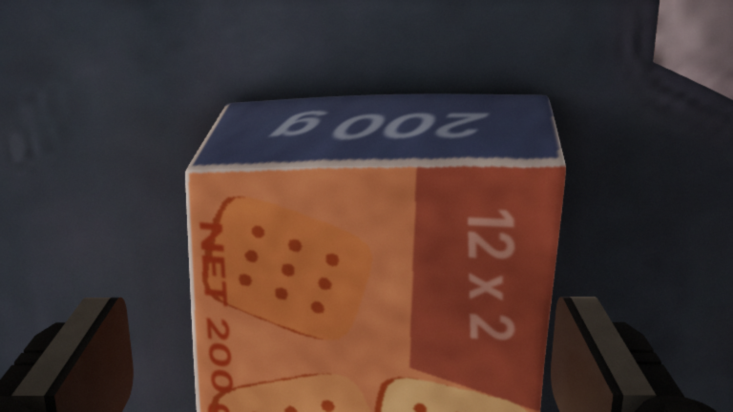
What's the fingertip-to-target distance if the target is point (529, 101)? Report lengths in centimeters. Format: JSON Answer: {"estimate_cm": 8}
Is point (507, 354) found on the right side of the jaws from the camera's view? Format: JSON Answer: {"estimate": true}
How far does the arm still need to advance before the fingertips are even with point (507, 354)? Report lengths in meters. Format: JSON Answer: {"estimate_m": 0.01}
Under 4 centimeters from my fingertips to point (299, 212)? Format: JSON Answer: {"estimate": true}
